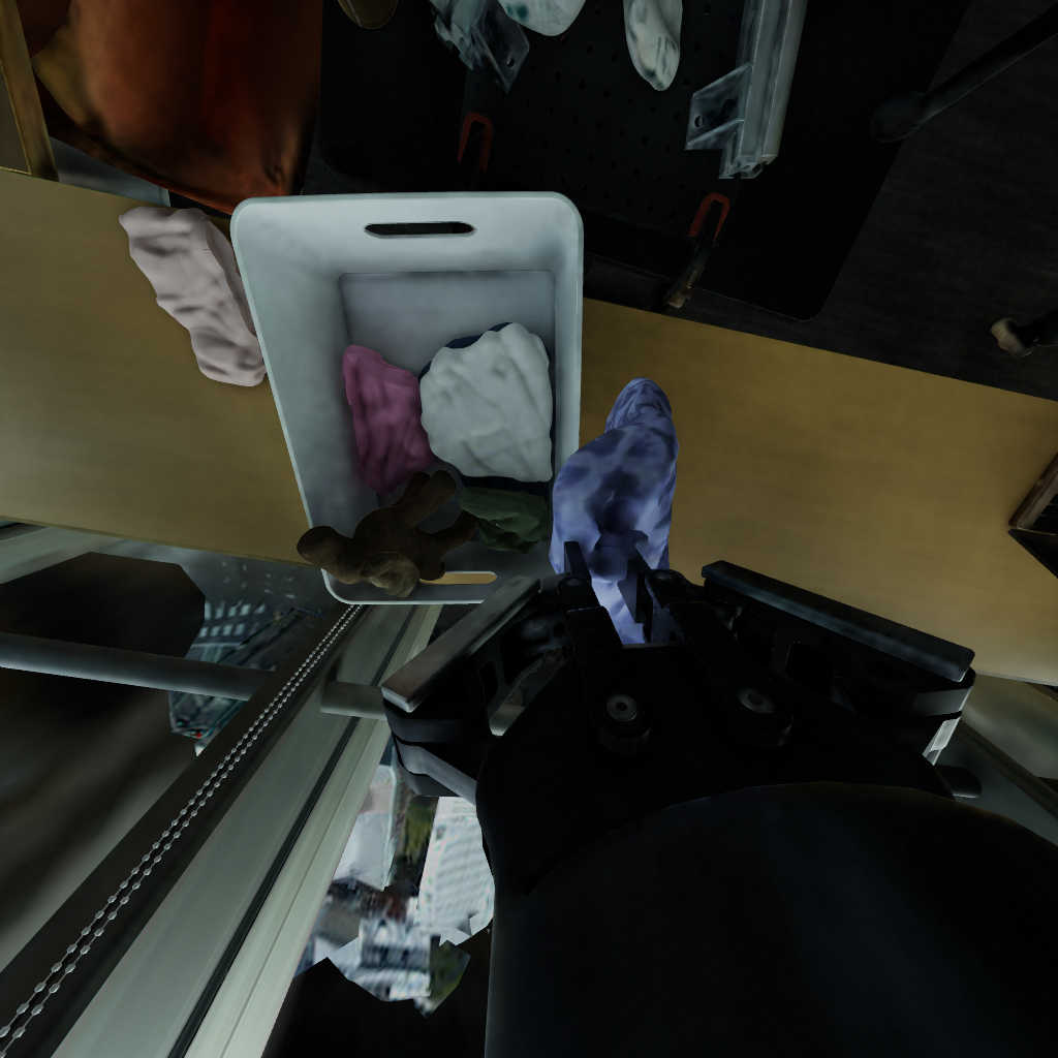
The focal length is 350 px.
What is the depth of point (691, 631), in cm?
8.7
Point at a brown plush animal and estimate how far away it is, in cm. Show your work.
Location: (386, 537)
Opposite edges: (373, 510), (414, 587)
Apparent span = sqrt((414 - 373)^2 + (587 - 510)^2) = 87 px
Physical span ≈ 10.2 cm
Distance from the camera = focal length * physical span / apparent span = 350 * 10.2 / 87 = 41.0 cm
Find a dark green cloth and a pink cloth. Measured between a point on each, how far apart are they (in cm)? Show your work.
Dark green cloth: pixel (491, 511), depth ≈ 42.1 cm
Pink cloth: pixel (392, 397), depth ≈ 41.7 cm
Gap across the image ≈ 18.2 cm
Depth gap = 42.1 - 41.7 = 0.4 cm
Distance = sqrt(gap across the image^2 + depth gap^2) = sqrt(18.2^2 + 0.4^2) = 18.2 cm
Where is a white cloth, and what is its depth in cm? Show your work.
Location: (483, 399)
Opposite edges: (421, 402), (552, 402)
Apparent span = 552 - 421 = 131 px
Physical span ≈ 15.9 cm
Distance from the camera = focal length * physical span / apparent span = 350 * 15.9 / 131 = 42.5 cm
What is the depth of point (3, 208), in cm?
40.4
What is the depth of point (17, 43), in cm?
36.7
